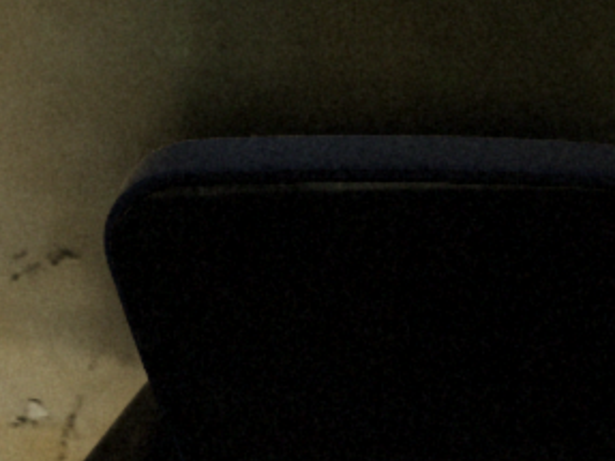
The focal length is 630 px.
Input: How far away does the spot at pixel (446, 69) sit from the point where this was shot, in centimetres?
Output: Approximately 7.8 cm.
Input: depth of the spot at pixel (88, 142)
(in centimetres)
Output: Approximately 8.8 cm.
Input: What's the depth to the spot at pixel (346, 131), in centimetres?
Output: Approximately 8.4 cm.
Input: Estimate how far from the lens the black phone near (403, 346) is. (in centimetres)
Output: Approximately 8.0 cm.
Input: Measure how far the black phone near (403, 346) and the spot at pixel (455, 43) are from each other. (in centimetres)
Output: Approximately 3.9 cm.
